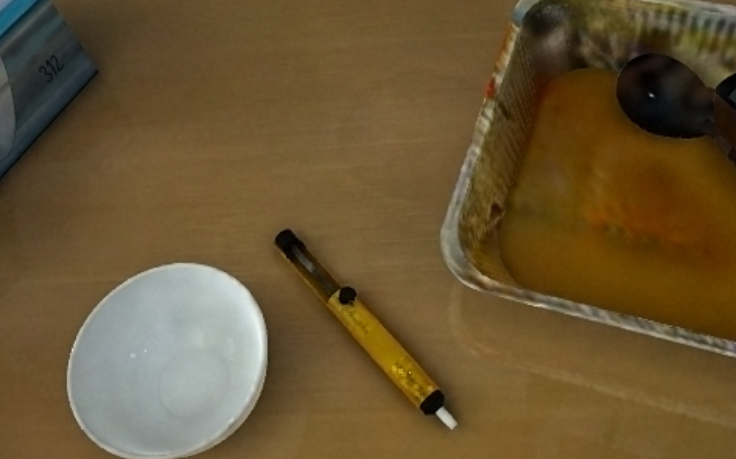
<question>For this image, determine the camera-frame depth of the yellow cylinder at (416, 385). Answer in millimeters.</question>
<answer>487 millimetres</answer>
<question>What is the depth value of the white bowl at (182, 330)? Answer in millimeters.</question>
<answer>529 millimetres</answer>
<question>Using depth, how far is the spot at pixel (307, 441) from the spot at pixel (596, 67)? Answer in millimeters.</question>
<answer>372 millimetres</answer>
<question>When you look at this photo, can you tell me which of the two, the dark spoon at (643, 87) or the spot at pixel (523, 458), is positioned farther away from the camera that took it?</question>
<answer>the dark spoon at (643, 87)</answer>
